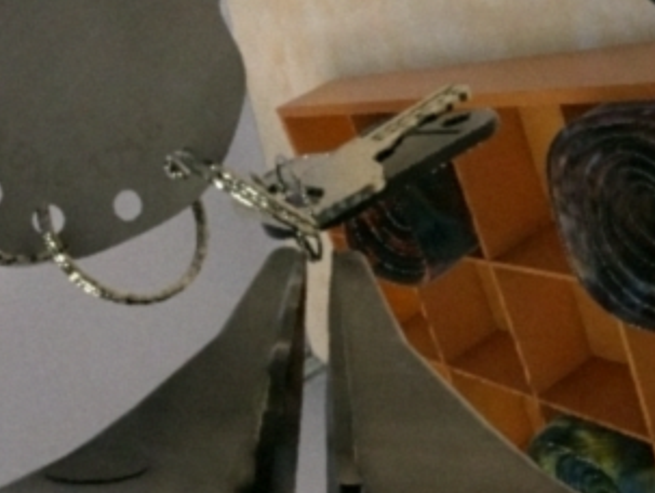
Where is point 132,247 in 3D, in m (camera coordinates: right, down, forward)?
(-0.168, 0.002, 0.788)

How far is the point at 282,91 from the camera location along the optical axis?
0.681 metres

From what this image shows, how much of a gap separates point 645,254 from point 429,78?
0.171 m

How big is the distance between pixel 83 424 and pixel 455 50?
0.536 meters

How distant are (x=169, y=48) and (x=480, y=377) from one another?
0.439 metres

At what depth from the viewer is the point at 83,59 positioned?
4.45 inches

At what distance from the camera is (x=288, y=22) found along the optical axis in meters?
0.622

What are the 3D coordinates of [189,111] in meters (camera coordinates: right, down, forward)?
(-0.018, -0.017, 0.119)

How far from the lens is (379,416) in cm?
8.4

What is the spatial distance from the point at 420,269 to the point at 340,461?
0.397 m

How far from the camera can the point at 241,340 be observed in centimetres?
10.1

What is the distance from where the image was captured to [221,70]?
0.121 metres

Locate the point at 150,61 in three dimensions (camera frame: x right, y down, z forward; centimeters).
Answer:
(-2.2, -2.3, 11.7)

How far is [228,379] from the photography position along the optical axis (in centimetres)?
9.1

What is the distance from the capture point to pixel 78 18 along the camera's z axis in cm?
11.3

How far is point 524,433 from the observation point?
1.965ft
